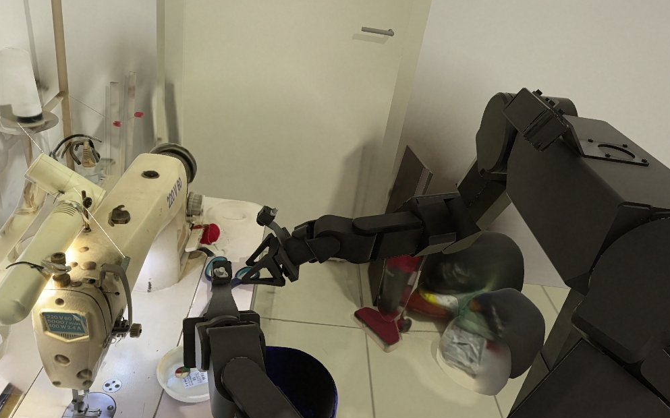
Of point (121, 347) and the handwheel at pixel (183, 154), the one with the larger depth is the handwheel at pixel (183, 154).
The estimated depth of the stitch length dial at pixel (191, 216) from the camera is 98.2 centimetres.
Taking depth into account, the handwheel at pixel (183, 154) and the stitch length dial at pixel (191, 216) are 12.2 centimetres apart.
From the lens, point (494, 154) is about 77.7 centimetres away.
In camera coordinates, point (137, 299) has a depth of 93.2 centimetres.
